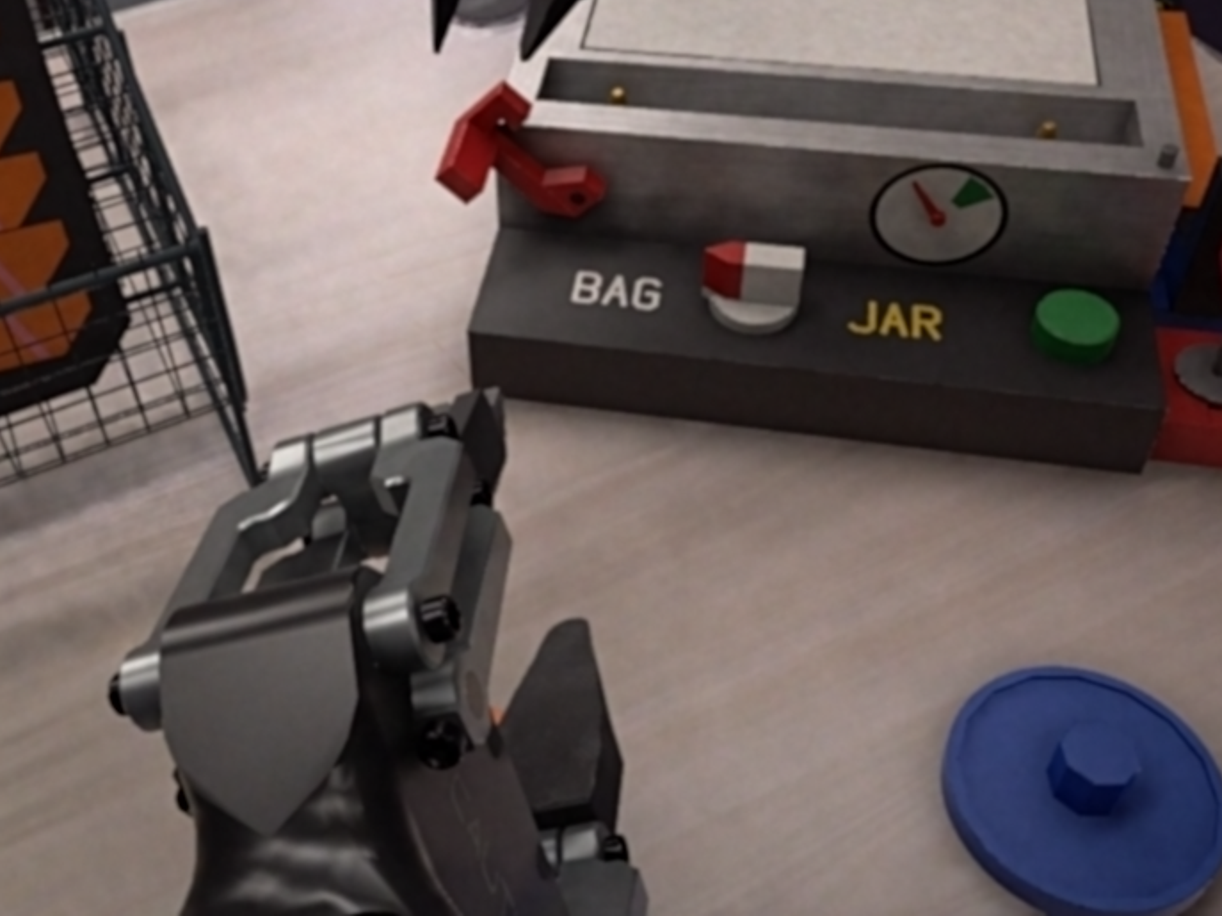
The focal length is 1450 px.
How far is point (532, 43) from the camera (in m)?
0.382
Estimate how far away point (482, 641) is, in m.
0.174
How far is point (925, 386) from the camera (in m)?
0.449
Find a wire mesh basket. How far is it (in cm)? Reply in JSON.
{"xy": [217, 333], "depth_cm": 41.7}
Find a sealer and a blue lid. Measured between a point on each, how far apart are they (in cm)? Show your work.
Sealer: pixel (973, 290), depth ≈ 47.5 cm
Blue lid: pixel (1077, 751), depth ≈ 36.7 cm
Gap in the image plane ≈ 12.2 cm
Depth gap = 47.5 − 36.7 = 10.8 cm
Distance = √(gap in the image plane² + depth gap²) = √(12.2² + 10.8²) = 16.3 cm
